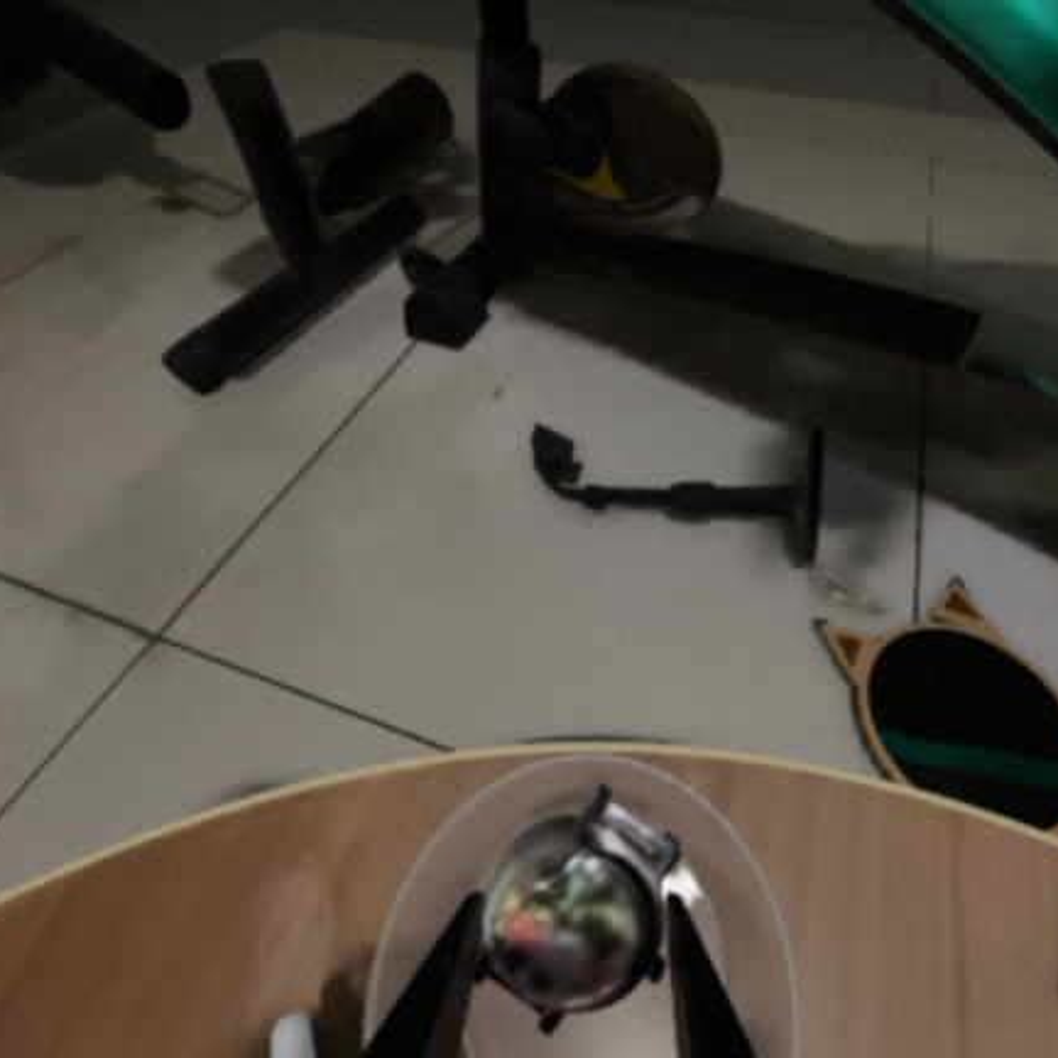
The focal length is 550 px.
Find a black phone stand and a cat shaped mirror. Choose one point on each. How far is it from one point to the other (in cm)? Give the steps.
Black phone stand: at (694, 500), depth ≈ 49.2 cm
Cat shaped mirror: at (1022, 767), depth ≈ 39.0 cm
Gap in the image plane ≈ 29.0 cm
Depth gap = 49.2 − 39.0 = 10.2 cm
Distance = √(gap in the image plane² + depth gap²) = √(29.0² + 10.2²) = 30.7 cm
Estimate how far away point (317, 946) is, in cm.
12.0
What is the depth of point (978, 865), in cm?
12.8
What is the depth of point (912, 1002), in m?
0.114
